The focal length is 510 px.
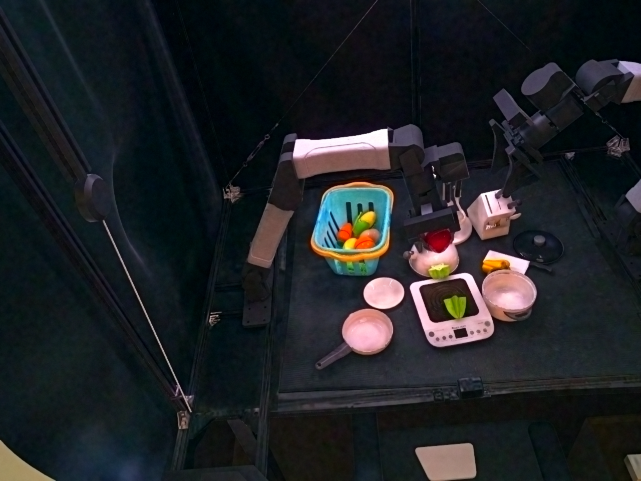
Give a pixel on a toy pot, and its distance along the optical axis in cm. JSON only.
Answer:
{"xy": [511, 289], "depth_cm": 120.2}

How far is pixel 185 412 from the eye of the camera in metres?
1.054

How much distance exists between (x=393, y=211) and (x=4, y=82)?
1.036 metres

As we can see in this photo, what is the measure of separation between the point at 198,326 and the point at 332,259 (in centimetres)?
41.4

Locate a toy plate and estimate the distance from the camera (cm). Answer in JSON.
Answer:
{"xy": [389, 287], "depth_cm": 126.2}

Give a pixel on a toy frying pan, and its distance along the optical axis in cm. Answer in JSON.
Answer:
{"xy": [360, 327], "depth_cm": 118.8}

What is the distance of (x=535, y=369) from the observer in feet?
3.463

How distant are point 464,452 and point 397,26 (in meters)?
1.043

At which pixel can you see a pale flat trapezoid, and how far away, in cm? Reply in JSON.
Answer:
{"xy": [432, 457], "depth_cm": 116.6}

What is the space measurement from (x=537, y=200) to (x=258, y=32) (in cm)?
88.1

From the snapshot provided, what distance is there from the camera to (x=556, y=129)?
0.947 metres

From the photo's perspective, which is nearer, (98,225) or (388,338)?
(98,225)

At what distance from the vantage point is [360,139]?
3.102 feet

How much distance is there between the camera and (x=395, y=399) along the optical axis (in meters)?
1.053

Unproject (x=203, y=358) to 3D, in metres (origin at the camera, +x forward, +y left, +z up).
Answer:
(1.189, 0.276, -0.278)

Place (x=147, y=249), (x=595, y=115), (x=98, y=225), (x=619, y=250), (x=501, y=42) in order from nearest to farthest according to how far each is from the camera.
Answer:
1. (x=98, y=225)
2. (x=147, y=249)
3. (x=619, y=250)
4. (x=501, y=42)
5. (x=595, y=115)

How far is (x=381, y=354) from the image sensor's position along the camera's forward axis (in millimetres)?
1132

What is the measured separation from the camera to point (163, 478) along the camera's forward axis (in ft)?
3.356

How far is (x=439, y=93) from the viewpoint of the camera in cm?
140.2

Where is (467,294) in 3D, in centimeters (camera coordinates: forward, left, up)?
(117.6, -34.3, -12.5)

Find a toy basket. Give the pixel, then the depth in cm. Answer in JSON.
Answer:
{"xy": [353, 191], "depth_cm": 137.0}

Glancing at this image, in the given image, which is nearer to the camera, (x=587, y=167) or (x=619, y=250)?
(x=619, y=250)
